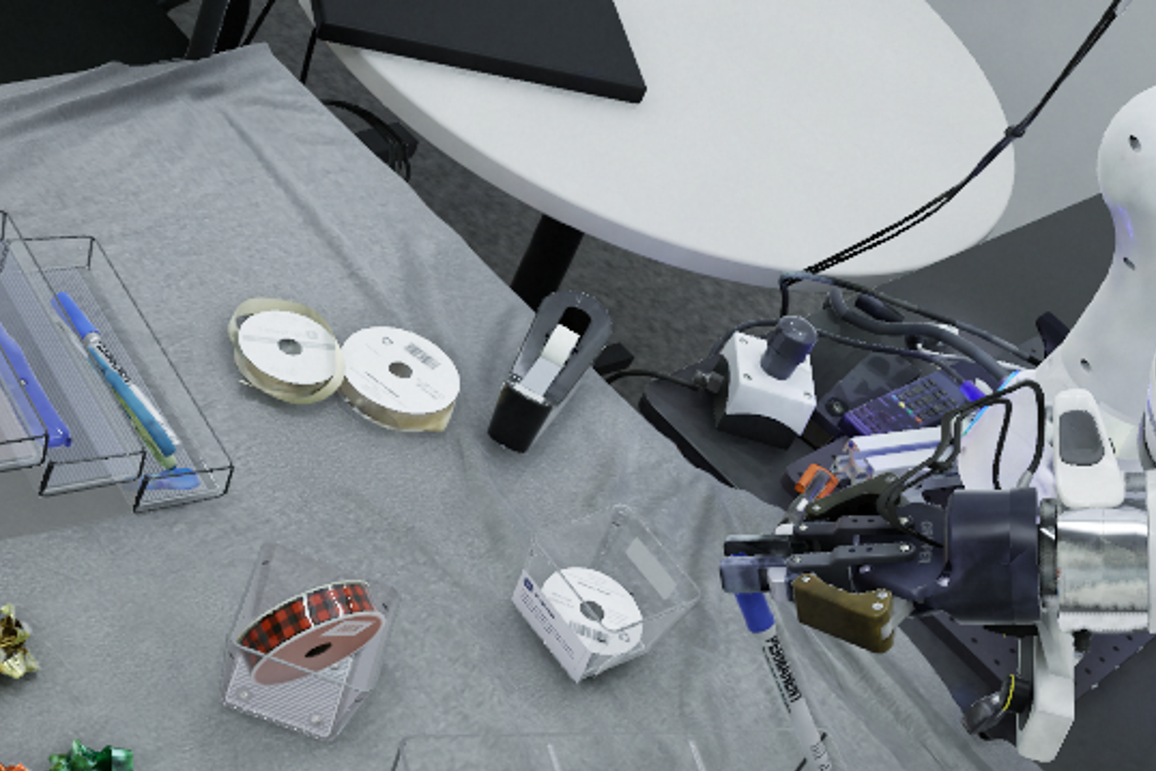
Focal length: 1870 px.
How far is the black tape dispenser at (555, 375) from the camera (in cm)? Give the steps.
True size ~ 5.4 cm
Opposite edges: (518, 356), (577, 386)
Apparent size = sqrt((577 - 518)**2 + (386 - 356)**2) = 66 px
Distance from the camera = focal length * true size / apparent size = 1870 * 5.4 / 66 = 153.0 cm
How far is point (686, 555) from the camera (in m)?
1.511
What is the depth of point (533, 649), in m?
1.379
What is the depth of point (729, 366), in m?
1.637
